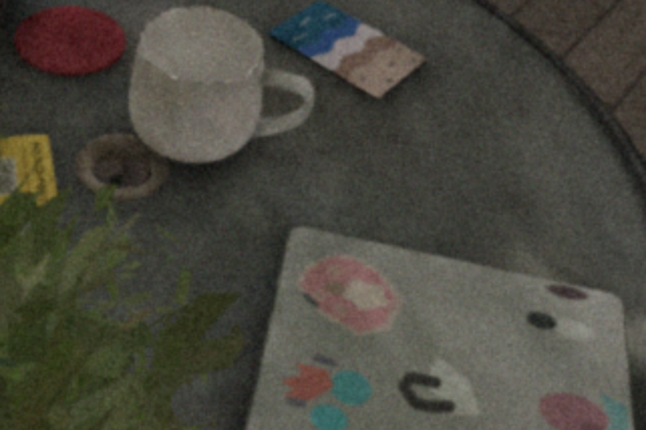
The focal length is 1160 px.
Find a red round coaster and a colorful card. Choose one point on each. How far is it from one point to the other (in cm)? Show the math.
Red round coaster: pixel (81, 41), depth ≈ 93.4 cm
Colorful card: pixel (331, 41), depth ≈ 97.0 cm
Gap across the image ≈ 20.4 cm
Depth gap = 97.0 − 93.4 = 3.6 cm
Total distance = √(gap across the image² + depth gap²) = √(20.4² + 3.6²) = 20.7 cm
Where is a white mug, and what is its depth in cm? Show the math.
Pixel: (194, 103)
Opposite edges: (180, 8), (241, 147)
Size in pixels = √((241 − 180)² + (147 − 8)²) = 152 px
True size ≈ 11.1 cm
Distance = focal length × true size ÷ size in pixels = 1160 × 11.1 ÷ 152 = 84.7 cm
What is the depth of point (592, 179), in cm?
87.6
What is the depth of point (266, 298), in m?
0.753
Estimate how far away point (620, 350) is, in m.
0.718
